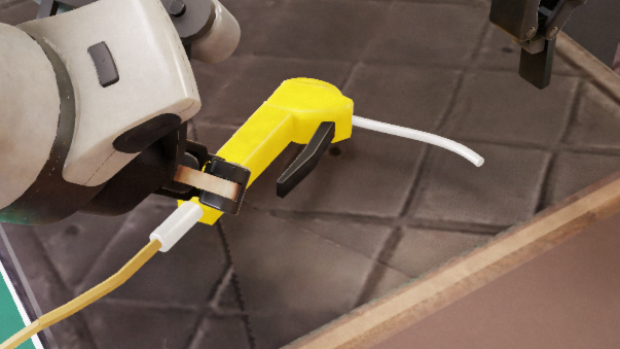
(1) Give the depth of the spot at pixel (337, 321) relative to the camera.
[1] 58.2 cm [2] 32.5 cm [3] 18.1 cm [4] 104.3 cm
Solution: [1]
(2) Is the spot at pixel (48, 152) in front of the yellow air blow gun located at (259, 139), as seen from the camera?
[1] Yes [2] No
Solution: [1]
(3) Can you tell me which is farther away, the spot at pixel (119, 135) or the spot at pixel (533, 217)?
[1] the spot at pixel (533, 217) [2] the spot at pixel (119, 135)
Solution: [1]
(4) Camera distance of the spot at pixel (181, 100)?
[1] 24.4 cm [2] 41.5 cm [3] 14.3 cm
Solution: [2]
